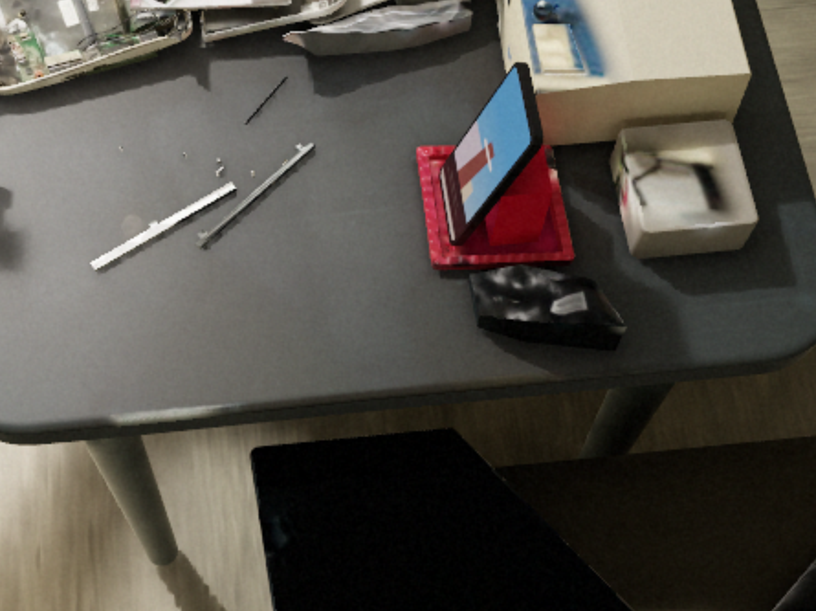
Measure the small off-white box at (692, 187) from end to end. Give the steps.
Physical size: about 10.7 cm
Opposite edges: (618, 194), (748, 182)
Size in the image = sqrt((748 - 618)^2 + (194 - 182)^2) = 131 px
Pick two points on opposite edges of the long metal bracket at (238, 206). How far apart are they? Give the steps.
Physical size: about 14.0 cm
Opposite edges: (196, 244), (310, 143)
Size in the image = sqrt((310 - 196)^2 + (244 - 143)^2) = 152 px
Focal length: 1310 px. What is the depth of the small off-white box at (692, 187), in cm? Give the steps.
Depth = focal length * physical size / size in the image = 1310 * 10.7 / 131 = 107.0 cm
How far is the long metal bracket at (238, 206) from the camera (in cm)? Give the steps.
Depth = focal length * physical size / size in the image = 1310 * 14.0 / 152 = 120.7 cm
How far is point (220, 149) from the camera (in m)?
1.166
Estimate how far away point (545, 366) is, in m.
1.077
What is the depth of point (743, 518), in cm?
120.4
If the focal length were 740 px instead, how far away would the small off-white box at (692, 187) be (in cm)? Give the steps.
Depth = focal length * physical size / size in the image = 740 * 10.7 / 131 = 60.4 cm
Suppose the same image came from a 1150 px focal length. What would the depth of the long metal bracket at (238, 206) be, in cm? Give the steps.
Depth = focal length * physical size / size in the image = 1150 * 14.0 / 152 = 105.9 cm
